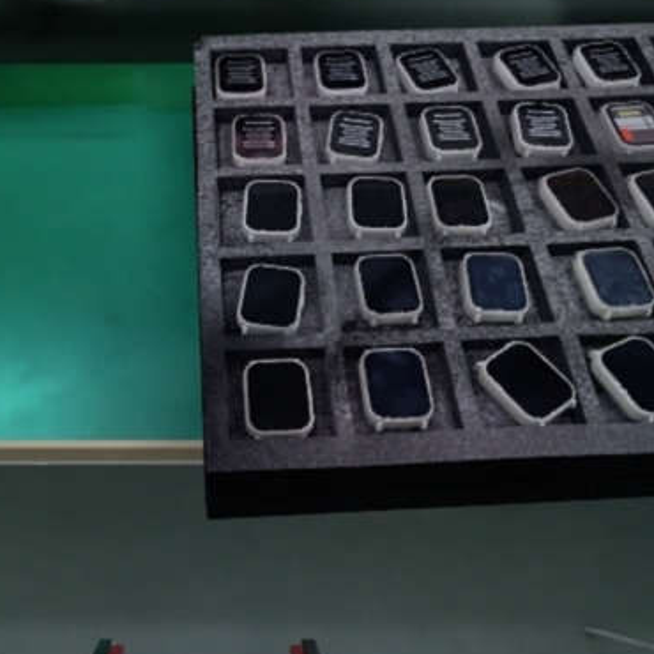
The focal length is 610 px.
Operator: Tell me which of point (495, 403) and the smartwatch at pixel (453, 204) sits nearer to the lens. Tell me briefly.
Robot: It's point (495, 403).
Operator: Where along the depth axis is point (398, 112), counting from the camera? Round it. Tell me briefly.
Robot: I'd say 19 inches.
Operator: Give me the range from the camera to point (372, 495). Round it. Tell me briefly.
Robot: About 14 inches.
